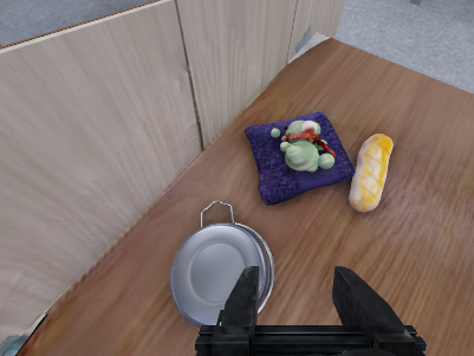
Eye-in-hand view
Forward distance along the tool axis, fingertips to the yellow toy bread, in cm?
Answer:
approx. 9.6 cm
Is the yellow toy bread left or right of the gripper, and by how much, in cm?
Answer:
9.5 cm to the right
The spot at (x=28, y=198) is to the right of the end effector, true?
Answer:
no
How far sideways, vertically and forward or back is the spot at (x=442, y=122) from the tool tip, in cm?
Answer:
21.0 cm to the right / 11.4 cm up / 16.2 cm forward
In the approach direction, what's the distance between the fingertips and the green plush toy near (x=307, y=159), in cm?
Answer:
approx. 9.3 cm
Give the horizontal offset in the image from the fingertips to the green plush toy near (x=307, y=159). In cm, please.
Answer:
2.4 cm to the right
I'm trying to aim at the spot at (x=131, y=111) — tell me the sideways and up/down shift. In cm, please.
Answer:
12.9 cm to the left / 11.3 cm up
Find how much the green plush toy near (x=307, y=159) is above or below the end effector axis, per the wrist camera. In cm, please.
Answer:
7.1 cm up
